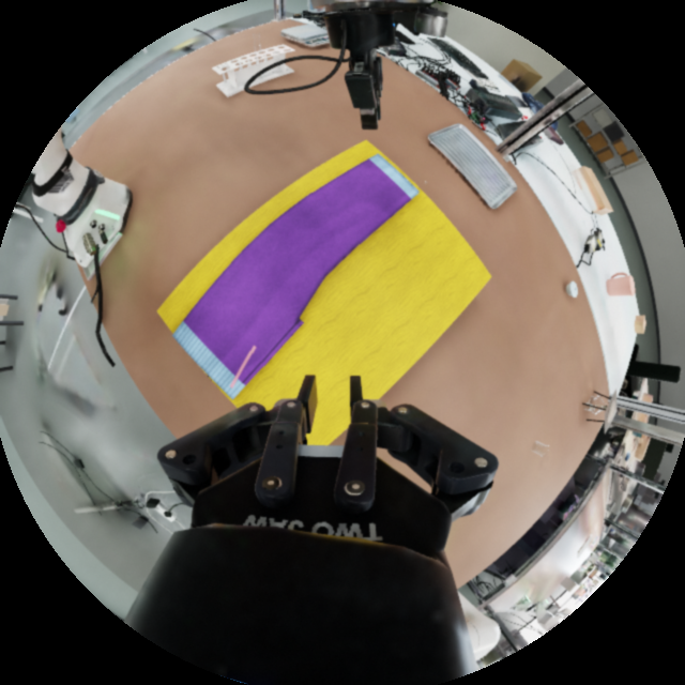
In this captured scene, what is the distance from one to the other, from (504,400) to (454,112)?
851 millimetres

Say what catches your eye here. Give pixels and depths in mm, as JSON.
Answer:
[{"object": "purple trousers", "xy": [278, 293], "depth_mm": 344}, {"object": "board", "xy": [428, 272], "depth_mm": 382}, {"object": "white test tube rack", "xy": [233, 88], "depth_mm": 361}, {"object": "pink mug", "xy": [613, 290], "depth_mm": 543}, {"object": "grey ridged tray", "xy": [489, 180], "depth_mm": 472}]

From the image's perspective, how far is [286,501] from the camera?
0.199 feet

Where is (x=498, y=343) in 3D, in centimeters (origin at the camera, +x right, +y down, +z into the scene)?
(36.4, 0.1, 49.3)

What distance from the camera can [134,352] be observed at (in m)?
0.388

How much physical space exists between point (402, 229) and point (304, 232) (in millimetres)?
163

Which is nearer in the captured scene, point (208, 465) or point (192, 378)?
point (208, 465)

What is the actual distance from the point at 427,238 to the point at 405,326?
16.3cm

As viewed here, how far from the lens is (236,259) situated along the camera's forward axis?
1.091ft

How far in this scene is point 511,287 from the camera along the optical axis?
1.618ft

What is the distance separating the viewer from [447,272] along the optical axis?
15.24 inches

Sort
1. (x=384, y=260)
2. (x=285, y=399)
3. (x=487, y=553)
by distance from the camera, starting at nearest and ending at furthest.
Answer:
(x=285, y=399) < (x=384, y=260) < (x=487, y=553)

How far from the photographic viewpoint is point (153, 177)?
14.38 inches

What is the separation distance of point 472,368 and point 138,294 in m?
0.741

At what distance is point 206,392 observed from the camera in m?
0.415

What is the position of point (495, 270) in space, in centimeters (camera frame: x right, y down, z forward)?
(36.1, -17.1, 48.4)

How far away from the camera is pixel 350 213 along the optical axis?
0.351 m

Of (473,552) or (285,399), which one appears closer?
(285,399)
